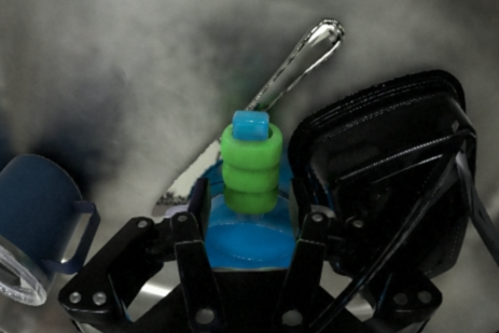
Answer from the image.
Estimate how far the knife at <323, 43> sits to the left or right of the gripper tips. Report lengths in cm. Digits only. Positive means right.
4.4

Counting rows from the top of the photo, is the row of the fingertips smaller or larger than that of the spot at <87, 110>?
larger

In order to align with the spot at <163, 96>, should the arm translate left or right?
left

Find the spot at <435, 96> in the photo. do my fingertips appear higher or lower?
lower

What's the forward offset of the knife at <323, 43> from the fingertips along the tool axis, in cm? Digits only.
1.8

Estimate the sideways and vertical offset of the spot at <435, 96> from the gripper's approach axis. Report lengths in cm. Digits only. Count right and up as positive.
12.8, 6.0

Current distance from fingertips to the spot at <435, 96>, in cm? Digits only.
14.2

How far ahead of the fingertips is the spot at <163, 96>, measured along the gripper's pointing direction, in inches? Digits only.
1.4

